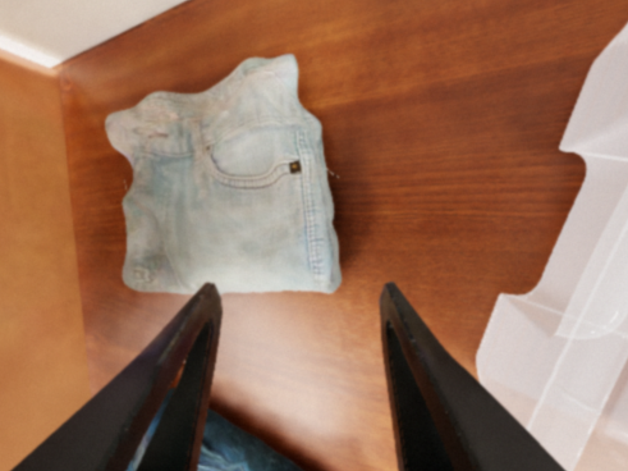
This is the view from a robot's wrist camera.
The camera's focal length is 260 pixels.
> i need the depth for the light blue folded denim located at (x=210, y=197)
In this image, the depth of the light blue folded denim located at (x=210, y=197) is roughly 25 centimetres.
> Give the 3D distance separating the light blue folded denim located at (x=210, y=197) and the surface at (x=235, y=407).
The actual distance between the light blue folded denim located at (x=210, y=197) and the surface at (x=235, y=407) is close to 24 centimetres.
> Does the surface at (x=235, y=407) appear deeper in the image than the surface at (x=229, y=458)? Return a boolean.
true
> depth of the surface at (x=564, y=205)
Looking through the camera, the surface at (x=564, y=205) is about 18 centimetres away.
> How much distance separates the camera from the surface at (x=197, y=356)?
Seen from the camera, the surface at (x=197, y=356) lies at a depth of 10 centimetres.
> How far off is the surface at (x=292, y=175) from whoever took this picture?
Along the camera's viewing axis, the surface at (x=292, y=175) is 20 centimetres out.
